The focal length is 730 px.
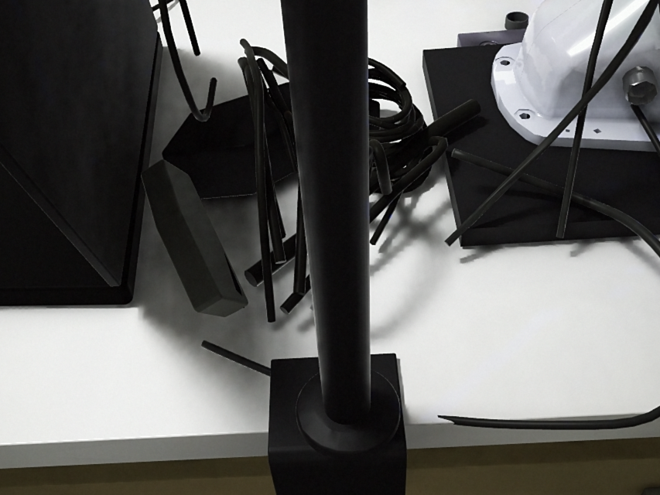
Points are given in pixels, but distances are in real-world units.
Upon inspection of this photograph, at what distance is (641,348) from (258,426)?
0.244 metres

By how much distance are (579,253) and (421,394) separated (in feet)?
0.548

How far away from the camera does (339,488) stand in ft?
1.450

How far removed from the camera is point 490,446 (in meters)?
0.628

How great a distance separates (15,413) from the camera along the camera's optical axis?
1.484ft

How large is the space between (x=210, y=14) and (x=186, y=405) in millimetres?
504

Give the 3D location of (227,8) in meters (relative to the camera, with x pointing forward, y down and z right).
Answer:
(0.810, -0.268, -0.114)

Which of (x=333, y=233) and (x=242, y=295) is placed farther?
(x=242, y=295)

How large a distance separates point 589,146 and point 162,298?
345mm

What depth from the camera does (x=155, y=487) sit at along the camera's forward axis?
0.631 meters

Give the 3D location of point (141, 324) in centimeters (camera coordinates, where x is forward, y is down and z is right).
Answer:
(49.7, 5.3, -13.0)

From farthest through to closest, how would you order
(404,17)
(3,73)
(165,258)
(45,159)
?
(404,17)
(165,258)
(45,159)
(3,73)

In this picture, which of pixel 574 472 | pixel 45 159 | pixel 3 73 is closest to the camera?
pixel 3 73

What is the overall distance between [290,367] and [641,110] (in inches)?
13.31

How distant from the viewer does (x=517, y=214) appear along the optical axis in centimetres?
52.3

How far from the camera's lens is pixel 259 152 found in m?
0.471

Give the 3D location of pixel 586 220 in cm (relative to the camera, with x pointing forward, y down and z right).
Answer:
(51.4, -1.9, 18.1)

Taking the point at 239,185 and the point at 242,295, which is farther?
the point at 239,185

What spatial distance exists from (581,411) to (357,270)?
20.0 centimetres

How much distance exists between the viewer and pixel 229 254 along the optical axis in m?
0.539

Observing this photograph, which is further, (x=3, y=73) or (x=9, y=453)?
(x=9, y=453)

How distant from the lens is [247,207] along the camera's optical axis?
0.575 m

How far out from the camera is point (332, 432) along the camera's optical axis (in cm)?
41.4
